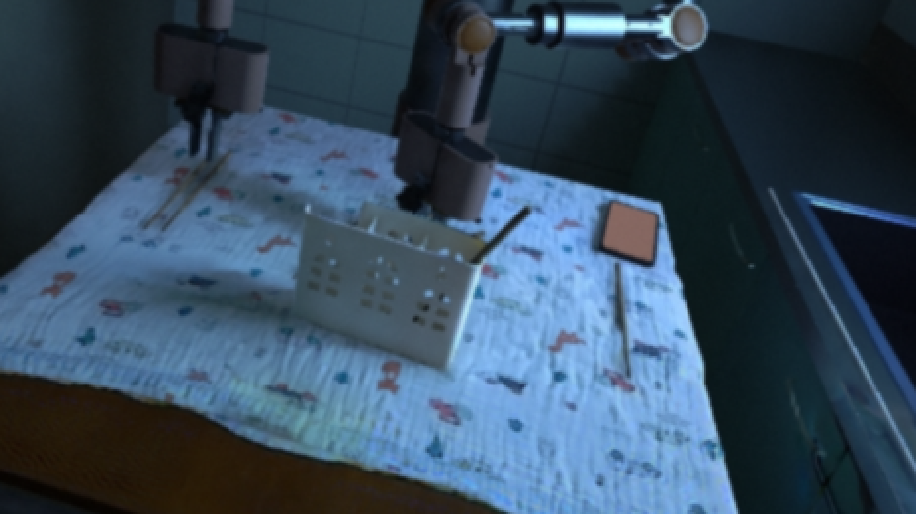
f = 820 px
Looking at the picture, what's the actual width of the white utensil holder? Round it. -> It measures about 19 centimeters.
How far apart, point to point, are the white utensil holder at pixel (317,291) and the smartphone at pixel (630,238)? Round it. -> 54 centimeters
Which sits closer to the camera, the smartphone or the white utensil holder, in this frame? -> The white utensil holder.
